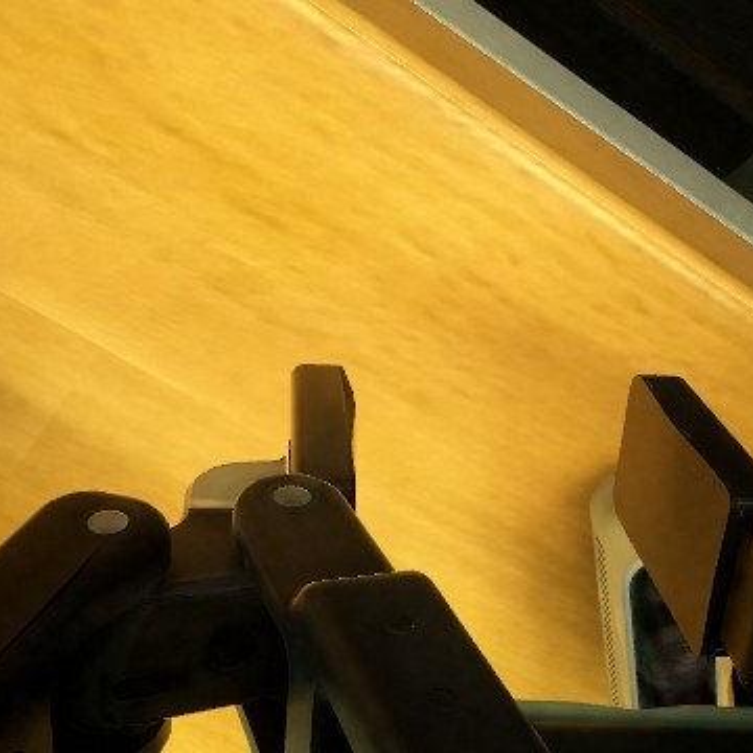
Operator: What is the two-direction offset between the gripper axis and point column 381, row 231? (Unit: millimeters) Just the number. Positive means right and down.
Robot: (-10, -12)
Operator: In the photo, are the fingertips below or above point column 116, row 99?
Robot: below
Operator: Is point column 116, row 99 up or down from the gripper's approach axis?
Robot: up
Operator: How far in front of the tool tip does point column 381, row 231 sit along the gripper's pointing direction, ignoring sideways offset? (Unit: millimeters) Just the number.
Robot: 58
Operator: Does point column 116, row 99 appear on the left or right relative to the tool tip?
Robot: left
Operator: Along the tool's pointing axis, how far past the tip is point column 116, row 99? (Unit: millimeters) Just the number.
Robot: 55
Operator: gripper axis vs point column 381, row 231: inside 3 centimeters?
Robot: yes
